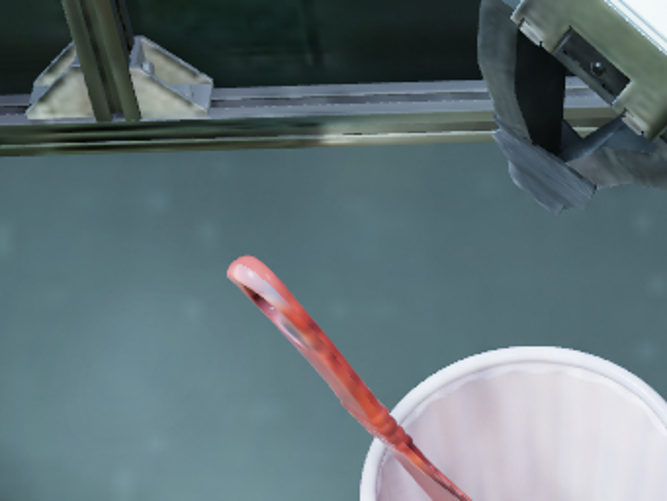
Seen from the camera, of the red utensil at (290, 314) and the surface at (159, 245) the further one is the surface at (159, 245).
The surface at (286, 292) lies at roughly 48 cm from the camera.
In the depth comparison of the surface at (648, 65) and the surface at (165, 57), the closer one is the surface at (648, 65).
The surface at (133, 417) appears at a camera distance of 69 cm.
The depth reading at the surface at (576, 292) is 71 cm.
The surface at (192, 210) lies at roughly 76 cm from the camera.
